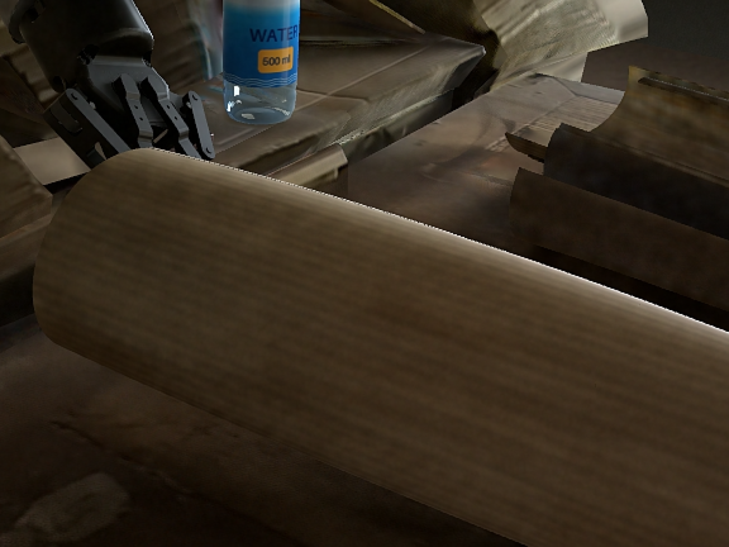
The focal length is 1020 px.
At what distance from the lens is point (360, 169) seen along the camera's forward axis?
0.968 m

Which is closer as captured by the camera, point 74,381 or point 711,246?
point 74,381

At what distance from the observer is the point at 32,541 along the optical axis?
0.506 m

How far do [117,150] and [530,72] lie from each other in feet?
2.569

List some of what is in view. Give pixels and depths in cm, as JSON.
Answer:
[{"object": "water bottle", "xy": [265, 91], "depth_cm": 86.6}, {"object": "long beige tube", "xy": [414, 329], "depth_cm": 48.4}]

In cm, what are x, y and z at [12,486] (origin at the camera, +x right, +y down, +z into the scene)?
(-18.6, 11.2, 54.0)

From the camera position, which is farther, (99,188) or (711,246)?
(711,246)

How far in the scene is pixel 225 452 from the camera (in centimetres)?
57.6

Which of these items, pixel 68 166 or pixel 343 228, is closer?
pixel 343 228

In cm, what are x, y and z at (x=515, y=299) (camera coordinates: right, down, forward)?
(7.2, 1.2, 48.4)

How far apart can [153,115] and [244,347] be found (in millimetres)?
227

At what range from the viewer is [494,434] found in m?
0.459

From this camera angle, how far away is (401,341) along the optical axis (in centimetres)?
48.4

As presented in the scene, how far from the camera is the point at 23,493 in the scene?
0.536 meters

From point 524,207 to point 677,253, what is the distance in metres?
0.121

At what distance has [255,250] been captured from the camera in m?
0.528

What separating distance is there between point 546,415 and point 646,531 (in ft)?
0.209

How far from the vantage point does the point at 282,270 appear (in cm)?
51.8
